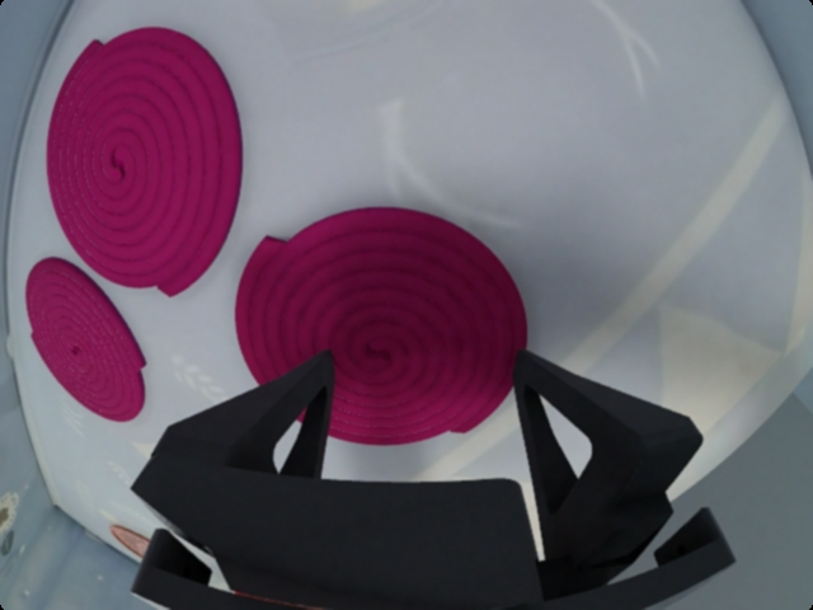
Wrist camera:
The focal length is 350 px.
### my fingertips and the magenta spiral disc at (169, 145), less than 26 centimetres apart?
yes

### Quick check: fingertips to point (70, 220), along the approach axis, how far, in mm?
Looks like 14 millimetres.

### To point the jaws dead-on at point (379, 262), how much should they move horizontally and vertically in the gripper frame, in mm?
Go 17 millimetres to the left and 36 millimetres up.

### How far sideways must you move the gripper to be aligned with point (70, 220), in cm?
It's 17.6 centimetres to the left.

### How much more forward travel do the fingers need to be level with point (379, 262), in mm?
Something like 13 millimetres.

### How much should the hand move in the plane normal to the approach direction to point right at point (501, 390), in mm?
To line the gripper up with point (501, 390) in its own frame, it should move 37 millimetres to the right and 26 millimetres down.

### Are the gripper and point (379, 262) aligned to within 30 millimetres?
no

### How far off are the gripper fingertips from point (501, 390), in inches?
About 1.8 inches from point (501, 390).

